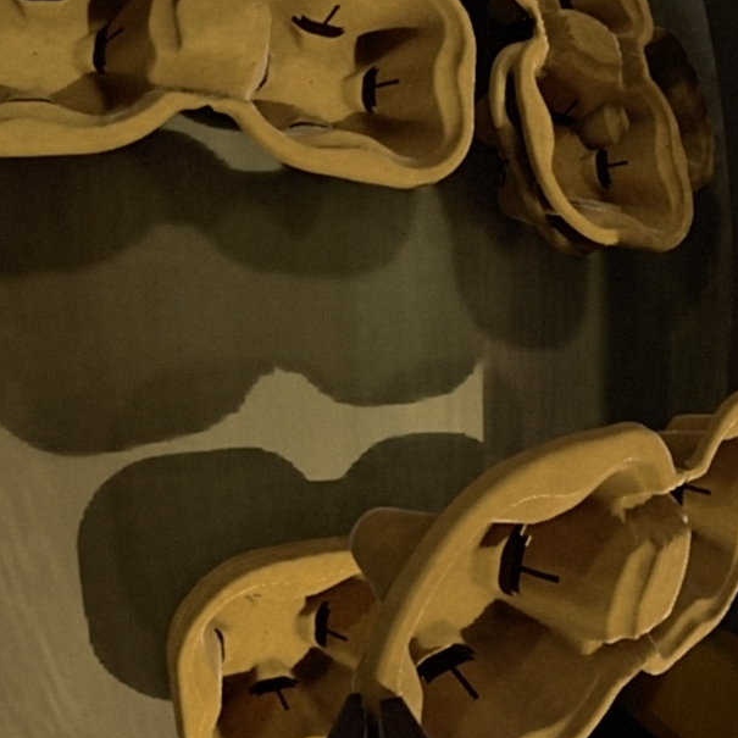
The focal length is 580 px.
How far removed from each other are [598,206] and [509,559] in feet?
0.668

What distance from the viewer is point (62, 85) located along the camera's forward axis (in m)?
0.183

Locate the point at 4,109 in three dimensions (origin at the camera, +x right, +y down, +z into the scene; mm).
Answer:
(-104, -86, 142)

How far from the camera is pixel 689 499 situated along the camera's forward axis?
224 mm

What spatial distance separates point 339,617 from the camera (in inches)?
9.32

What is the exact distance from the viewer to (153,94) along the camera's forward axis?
0.167 meters

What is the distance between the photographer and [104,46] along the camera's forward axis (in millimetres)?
181

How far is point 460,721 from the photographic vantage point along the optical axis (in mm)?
137

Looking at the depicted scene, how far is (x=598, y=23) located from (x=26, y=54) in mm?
259

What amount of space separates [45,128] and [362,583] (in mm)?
209

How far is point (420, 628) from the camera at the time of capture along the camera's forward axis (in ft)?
0.511

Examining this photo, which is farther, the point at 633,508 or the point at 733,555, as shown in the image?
the point at 733,555

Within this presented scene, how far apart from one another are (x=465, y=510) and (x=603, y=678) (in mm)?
110

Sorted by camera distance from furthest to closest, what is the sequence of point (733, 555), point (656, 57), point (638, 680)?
point (638, 680)
point (656, 57)
point (733, 555)

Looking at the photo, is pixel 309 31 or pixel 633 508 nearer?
pixel 633 508

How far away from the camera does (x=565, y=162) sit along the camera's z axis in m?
0.293

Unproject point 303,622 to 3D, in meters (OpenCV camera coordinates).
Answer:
(-0.029, 0.113, 0.243)

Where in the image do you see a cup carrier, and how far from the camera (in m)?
[162,6], 0.164 m
